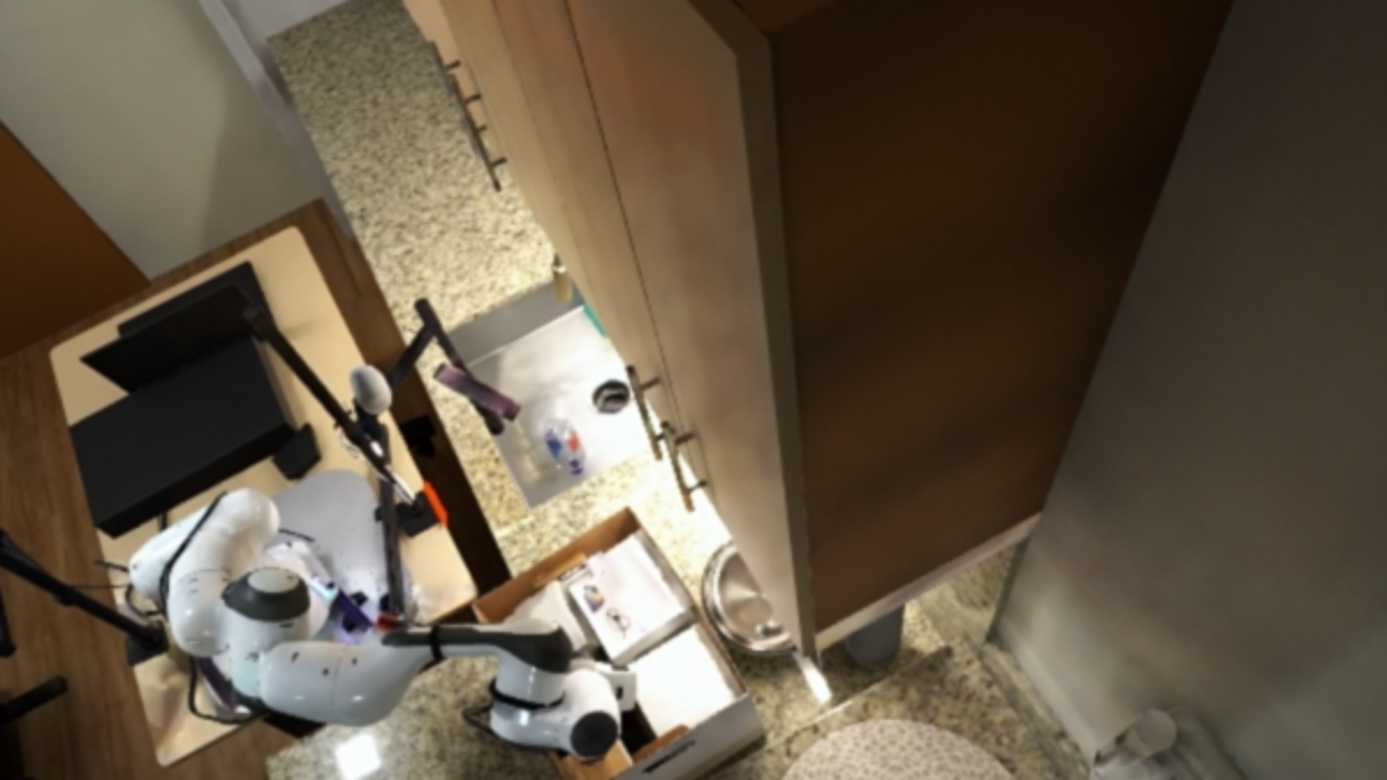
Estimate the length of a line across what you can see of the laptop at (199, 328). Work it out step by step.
Actual size: about 41.6 cm
Endpoints: (103, 377), (264, 296)
Size in the image = sqrt((264 - 103)^2 + (377 - 296)^2) = 180 px
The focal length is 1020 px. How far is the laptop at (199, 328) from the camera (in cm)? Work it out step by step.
Depth = focal length * actual size / size in the image = 1020 * 41.6 / 180 = 235.7 cm
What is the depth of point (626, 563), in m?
1.75
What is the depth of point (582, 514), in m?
2.08
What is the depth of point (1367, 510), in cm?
71.6
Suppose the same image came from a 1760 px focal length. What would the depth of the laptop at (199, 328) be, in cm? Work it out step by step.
Depth = focal length * actual size / size in the image = 1760 * 41.6 / 180 = 406.8 cm
